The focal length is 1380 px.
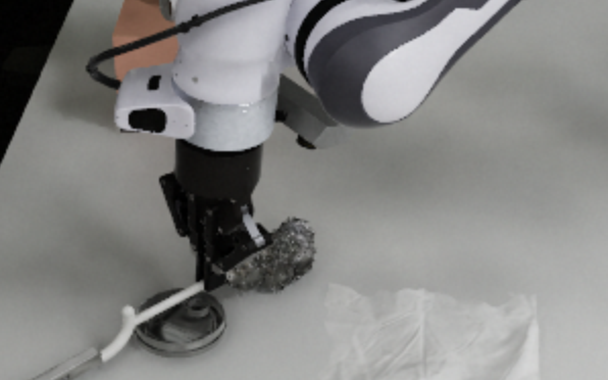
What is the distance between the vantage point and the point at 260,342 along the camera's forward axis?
1271mm

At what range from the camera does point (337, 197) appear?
1472 millimetres

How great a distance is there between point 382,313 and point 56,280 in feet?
1.03

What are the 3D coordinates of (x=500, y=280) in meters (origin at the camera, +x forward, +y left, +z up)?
(1.347, -0.193, -0.089)

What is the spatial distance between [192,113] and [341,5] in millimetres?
153

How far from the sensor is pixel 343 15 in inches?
42.27

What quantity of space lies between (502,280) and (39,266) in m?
0.45

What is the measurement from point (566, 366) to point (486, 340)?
78 mm

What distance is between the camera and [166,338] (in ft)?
4.15

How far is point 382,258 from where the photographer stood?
137.9cm

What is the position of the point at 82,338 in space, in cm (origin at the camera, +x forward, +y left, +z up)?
(127.8, 20.0, -13.4)

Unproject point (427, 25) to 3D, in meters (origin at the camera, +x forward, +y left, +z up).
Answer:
(1.060, -0.095, 0.126)

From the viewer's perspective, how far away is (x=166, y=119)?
3.763ft

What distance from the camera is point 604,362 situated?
124.3 centimetres

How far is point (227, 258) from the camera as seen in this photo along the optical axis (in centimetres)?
123.1

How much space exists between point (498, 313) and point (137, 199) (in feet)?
1.34

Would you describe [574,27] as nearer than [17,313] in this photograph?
No

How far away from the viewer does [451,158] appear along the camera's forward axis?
5.044ft

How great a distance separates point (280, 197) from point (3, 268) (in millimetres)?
293
